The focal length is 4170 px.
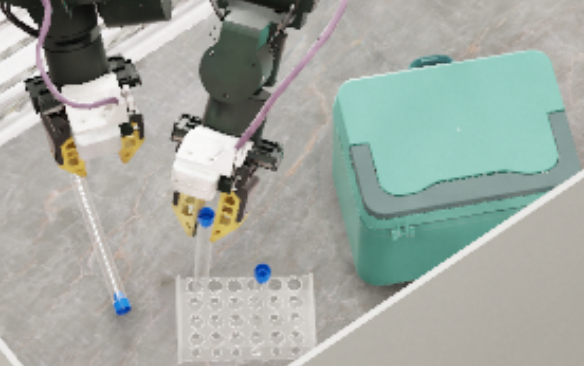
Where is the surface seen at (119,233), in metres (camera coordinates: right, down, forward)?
(-0.167, 0.049, 4.032)

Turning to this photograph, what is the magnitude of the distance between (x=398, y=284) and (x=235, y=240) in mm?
163

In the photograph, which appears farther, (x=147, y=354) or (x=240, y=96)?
(x=147, y=354)

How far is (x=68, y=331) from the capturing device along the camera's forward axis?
156.60 inches

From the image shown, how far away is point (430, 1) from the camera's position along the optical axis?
13.701 ft

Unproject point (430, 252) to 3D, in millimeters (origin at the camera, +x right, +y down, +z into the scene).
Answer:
(132, 66, 3967)

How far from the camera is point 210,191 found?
146.57 inches

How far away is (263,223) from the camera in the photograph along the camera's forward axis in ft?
13.268

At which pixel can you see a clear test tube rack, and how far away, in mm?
(284,320), 3955 mm

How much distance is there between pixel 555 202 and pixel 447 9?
1.173 metres

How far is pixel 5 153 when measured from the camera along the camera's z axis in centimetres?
407.1

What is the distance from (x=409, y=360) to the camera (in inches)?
120.64

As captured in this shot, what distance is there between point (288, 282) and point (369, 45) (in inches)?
11.01

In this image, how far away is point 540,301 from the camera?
315.7 cm

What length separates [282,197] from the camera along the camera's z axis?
4059 mm

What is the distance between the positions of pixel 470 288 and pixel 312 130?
3.528 ft
